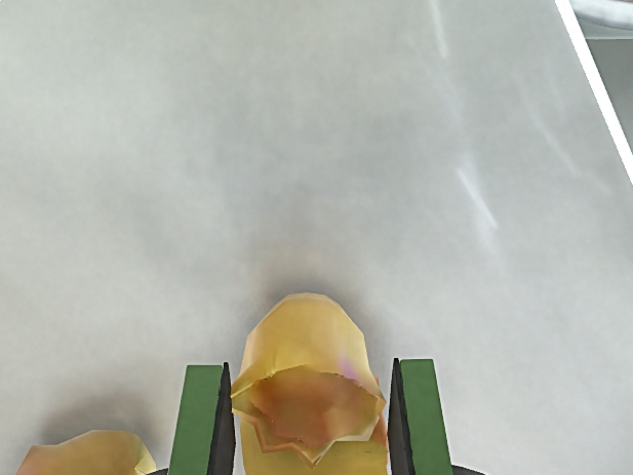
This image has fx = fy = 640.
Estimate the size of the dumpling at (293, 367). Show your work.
Physical size ~ 3.6 cm
Edges: (260, 321), (347, 441)
Size in the image = sqrt((347 - 260)**2 + (441 - 321)**2) = 148 px
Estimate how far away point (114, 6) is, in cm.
13.3
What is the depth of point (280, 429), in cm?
14.6
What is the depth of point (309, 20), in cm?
13.4
